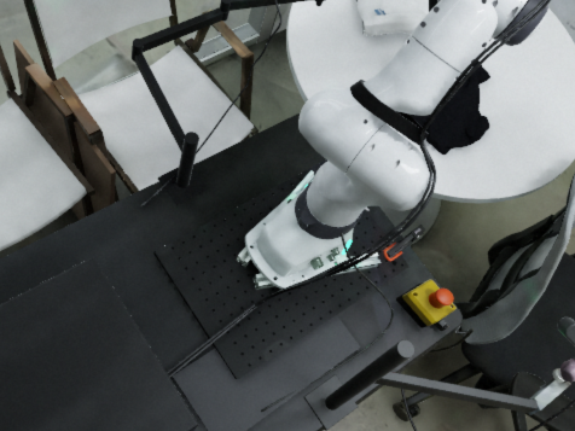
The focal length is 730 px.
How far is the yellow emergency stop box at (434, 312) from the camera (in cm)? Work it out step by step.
Actual span ~ 11.1 cm
Endpoints: (411, 287), (448, 327)
Apparent span = sqrt((448 - 411)**2 + (327 - 287)**2) = 54 px
Distance = focal length * actual span / apparent span = 730 * 11.1 / 54 = 150.1 cm
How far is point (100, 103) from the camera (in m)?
2.06
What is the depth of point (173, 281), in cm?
142.4
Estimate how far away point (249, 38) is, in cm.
277.5
